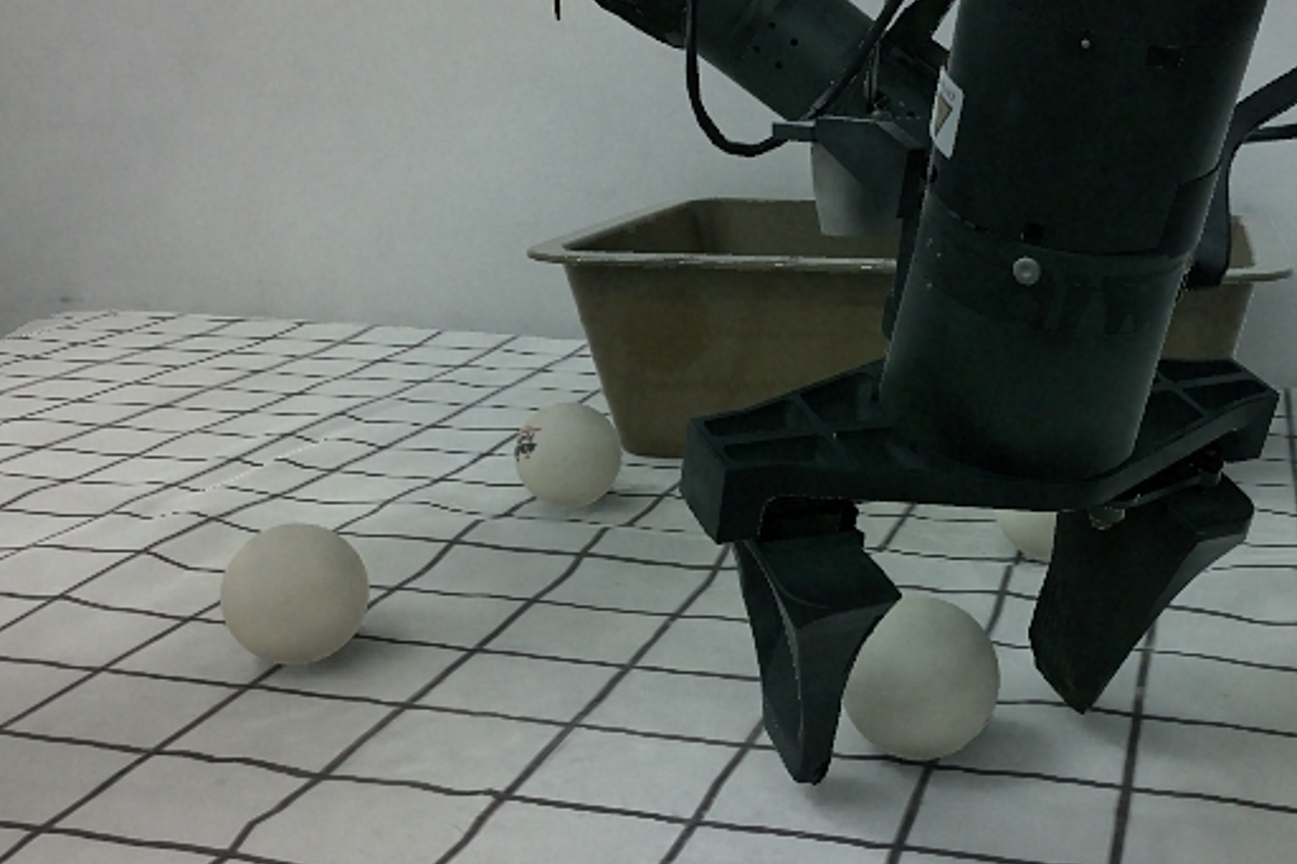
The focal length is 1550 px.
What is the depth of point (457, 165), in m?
0.913
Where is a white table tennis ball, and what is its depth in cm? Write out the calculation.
Location: (548, 462)
Opposite edges: (514, 454), (622, 454)
Size in pixels = 622 - 514 = 108 px
Physical size ≈ 4.0 cm
Distance = focal length × physical size / size in pixels = 1550 × 4.0 / 108 = 57.4 cm
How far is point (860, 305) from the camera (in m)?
0.605
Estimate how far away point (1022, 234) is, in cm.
29.1
